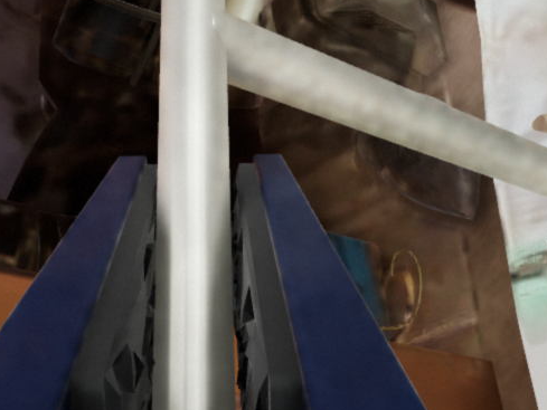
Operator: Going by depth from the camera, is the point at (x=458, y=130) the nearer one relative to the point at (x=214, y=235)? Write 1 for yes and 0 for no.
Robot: 0
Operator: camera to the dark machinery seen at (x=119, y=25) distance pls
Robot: 30.0 inches
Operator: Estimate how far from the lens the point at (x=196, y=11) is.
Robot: 3.1 inches
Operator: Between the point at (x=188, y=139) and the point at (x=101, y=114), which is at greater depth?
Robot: the point at (x=101, y=114)
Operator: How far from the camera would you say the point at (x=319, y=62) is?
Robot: 3.5 inches
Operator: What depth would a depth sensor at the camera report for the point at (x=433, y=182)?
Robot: 25.9 inches
